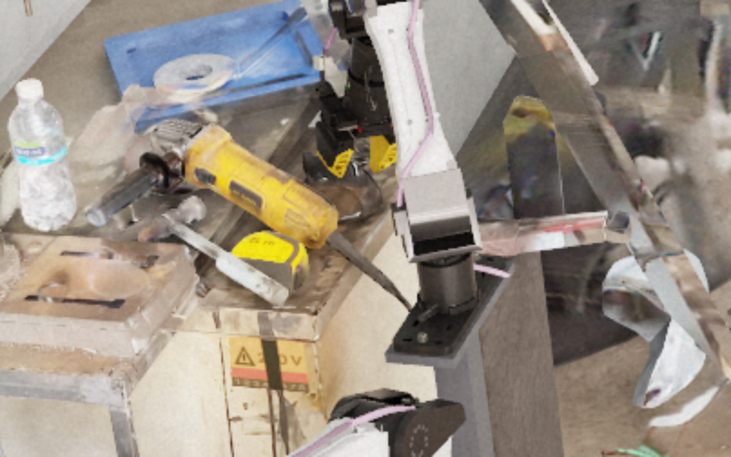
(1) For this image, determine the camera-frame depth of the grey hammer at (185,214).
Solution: Approximately 4.42 meters.
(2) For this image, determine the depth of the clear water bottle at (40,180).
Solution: Approximately 4.43 meters.
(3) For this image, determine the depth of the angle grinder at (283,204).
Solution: Approximately 4.40 meters.
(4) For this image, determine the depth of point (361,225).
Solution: Approximately 4.49 meters.
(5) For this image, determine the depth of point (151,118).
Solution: Approximately 4.64 meters.
